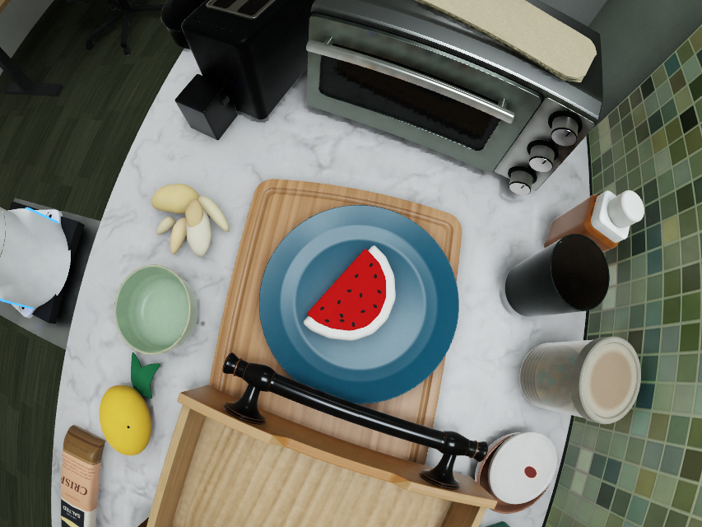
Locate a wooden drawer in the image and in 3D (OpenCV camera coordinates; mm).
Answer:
[248,474], at (-130, 267, 410)

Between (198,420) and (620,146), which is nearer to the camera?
(198,420)

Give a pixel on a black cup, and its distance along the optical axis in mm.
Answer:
(580,282), 435 mm

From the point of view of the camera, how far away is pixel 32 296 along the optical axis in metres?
0.430

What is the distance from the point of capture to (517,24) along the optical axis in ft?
1.201

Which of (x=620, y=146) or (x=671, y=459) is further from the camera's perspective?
(x=620, y=146)

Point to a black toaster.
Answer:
(258, 6)

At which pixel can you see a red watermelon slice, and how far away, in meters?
[334, 311], 0.442 meters

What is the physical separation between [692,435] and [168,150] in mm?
794

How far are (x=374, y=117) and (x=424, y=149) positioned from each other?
95mm

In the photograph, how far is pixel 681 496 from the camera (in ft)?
0.722

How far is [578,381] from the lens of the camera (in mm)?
337

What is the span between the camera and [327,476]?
1.362 ft

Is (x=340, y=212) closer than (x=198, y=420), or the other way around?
(x=198, y=420)

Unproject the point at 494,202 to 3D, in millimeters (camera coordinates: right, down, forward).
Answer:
(218, -92, 538)

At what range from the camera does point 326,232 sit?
49.1 centimetres

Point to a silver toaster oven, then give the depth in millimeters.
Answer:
(453, 103), 442 millimeters

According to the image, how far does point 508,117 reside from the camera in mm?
394

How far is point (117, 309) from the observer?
0.427 meters

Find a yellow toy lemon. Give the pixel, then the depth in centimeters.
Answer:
(119, 411), 38.8 centimeters

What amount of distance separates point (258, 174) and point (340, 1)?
271mm

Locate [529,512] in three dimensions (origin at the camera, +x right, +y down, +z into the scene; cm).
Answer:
(26.9, 37.9, 43.5)

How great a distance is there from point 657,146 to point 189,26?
25.46 inches
